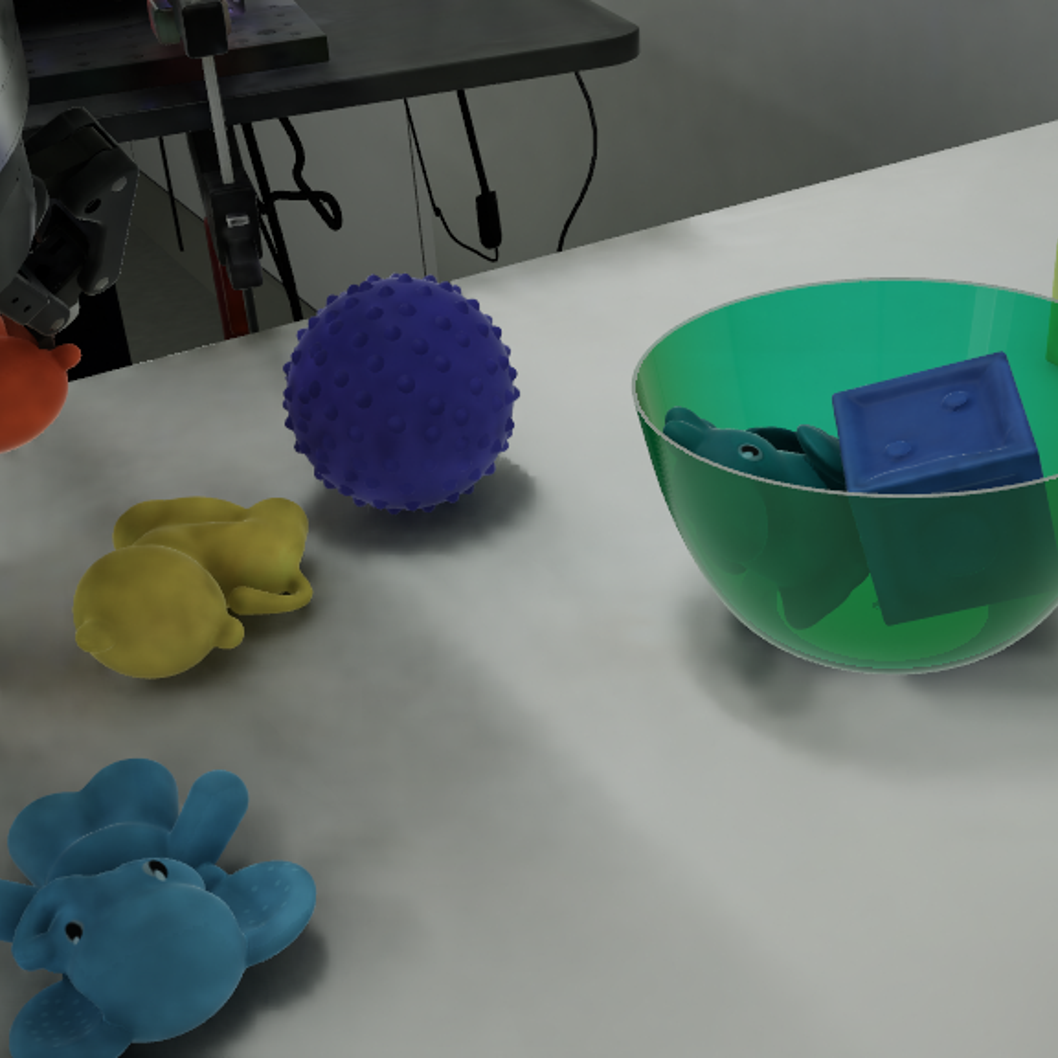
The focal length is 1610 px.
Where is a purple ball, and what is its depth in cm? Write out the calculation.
Pixel: (399, 353)
Opposite edges: (282, 393), (519, 393)
Apparent size = 519 - 282 = 237 px
Actual size ≈ 8.3 cm
Distance from the camera = focal length · actual size / apparent size = 1610 · 8.3 / 237 = 56.4 cm
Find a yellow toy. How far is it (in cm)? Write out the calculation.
Pixel: (193, 585)
Opposite edges: (75, 592), (306, 580)
Apparent size = √((306 - 75)² + (592 - 580)²) = 231 px
Actual size ≈ 7.9 cm
Distance from the camera = focal length · actual size / apparent size = 1610 · 7.9 / 231 = 55.1 cm
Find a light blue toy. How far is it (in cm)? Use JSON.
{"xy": [107, 884], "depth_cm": 37.6}
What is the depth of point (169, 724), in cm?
49.1
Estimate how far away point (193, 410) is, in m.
0.691
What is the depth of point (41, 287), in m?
0.496
